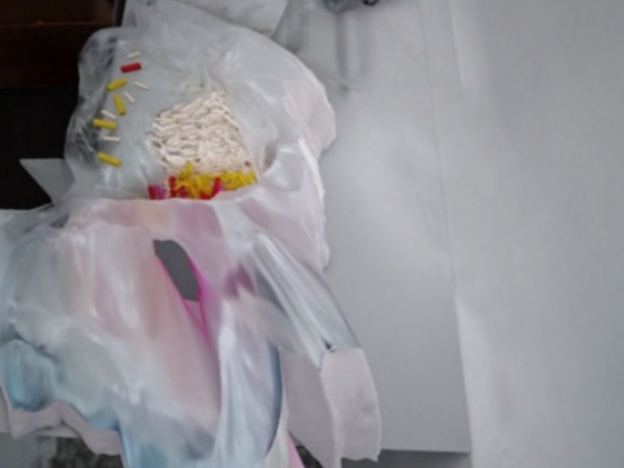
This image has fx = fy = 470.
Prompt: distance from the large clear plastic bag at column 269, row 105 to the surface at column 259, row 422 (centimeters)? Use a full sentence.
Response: A string stretched from the large clear plastic bag at column 269, row 105 to the surface at column 259, row 422 would measure 58.1 centimetres.

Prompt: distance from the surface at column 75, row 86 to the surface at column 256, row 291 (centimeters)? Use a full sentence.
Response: A string stretched from the surface at column 75, row 86 to the surface at column 256, row 291 would measure 99.0 centimetres.

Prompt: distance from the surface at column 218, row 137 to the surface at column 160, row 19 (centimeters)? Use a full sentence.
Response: A string stretched from the surface at column 218, row 137 to the surface at column 160, row 19 would measure 29.1 centimetres.

